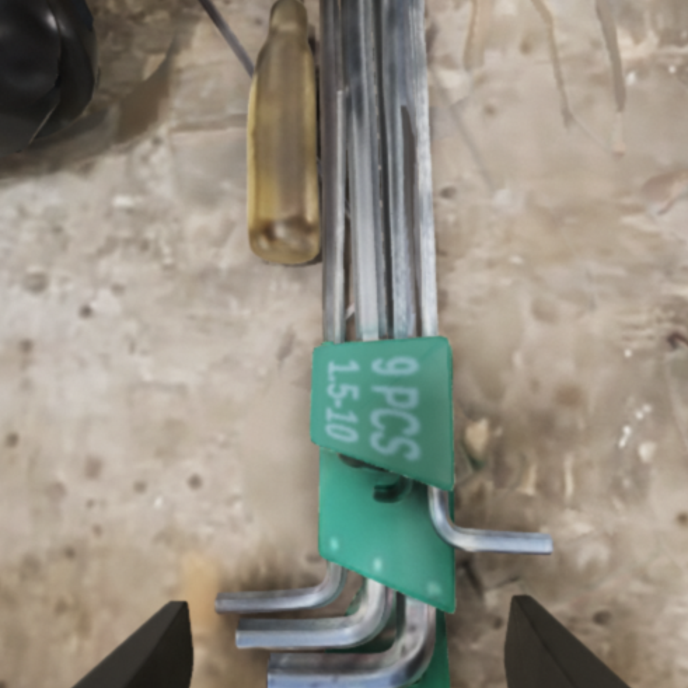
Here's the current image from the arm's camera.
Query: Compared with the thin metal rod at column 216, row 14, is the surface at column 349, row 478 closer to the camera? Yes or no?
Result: Yes.
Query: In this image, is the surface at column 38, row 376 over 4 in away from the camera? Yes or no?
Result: Yes.
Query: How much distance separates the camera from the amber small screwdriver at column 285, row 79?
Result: 18.0 cm.
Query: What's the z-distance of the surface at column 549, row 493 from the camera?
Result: 17.9 cm.
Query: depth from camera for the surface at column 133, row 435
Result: 18.7 cm.
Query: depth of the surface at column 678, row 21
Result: 19.5 cm.
